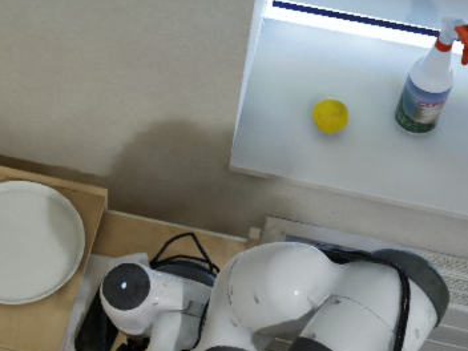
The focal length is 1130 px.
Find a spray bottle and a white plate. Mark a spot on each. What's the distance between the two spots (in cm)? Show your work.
Spray bottle: pixel (430, 92), depth ~ 209.4 cm
White plate: pixel (43, 241), depth ~ 213.3 cm
Gap in the image plane ~ 77.4 cm
Depth gap = 213.3 - 209.4 = 3.9 cm
Distance = sqrt(gap in the image plane**2 + depth gap**2) = sqrt(77.4**2 + 3.9**2) = 77.5 cm
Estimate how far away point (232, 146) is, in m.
2.158
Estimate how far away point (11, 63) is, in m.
2.131
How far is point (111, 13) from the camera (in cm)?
194.2
